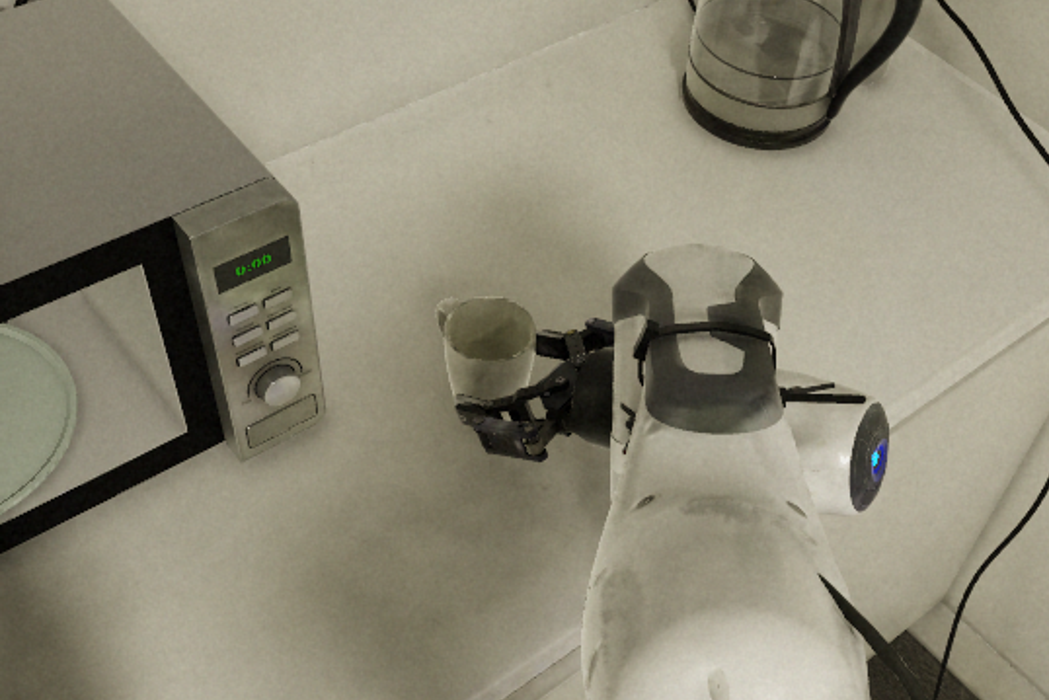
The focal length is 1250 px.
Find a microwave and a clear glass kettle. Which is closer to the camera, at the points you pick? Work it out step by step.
Microwave: pixel (145, 344), depth ≈ 91.6 cm
Clear glass kettle: pixel (741, 57), depth ≈ 122.0 cm
Comparison: 91.6 < 122.0
Closer: microwave
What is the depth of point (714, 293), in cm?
66.7
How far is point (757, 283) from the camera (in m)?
0.700
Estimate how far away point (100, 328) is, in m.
1.000
